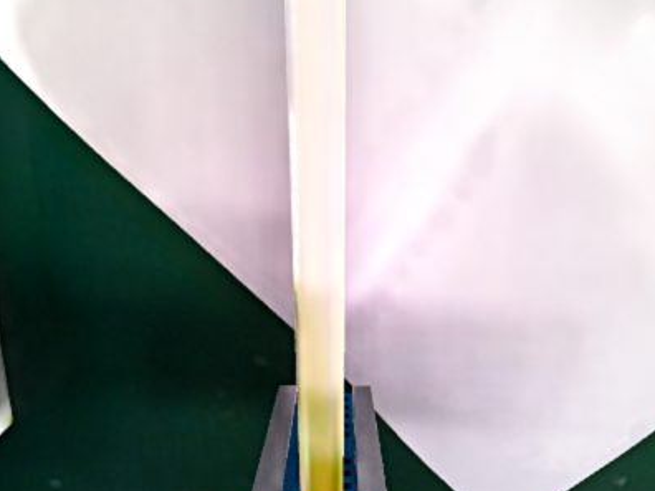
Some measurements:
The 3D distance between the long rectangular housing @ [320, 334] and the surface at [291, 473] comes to four centimetres.
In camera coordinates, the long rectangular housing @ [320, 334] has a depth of eleven centimetres.
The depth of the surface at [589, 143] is fifteen centimetres.
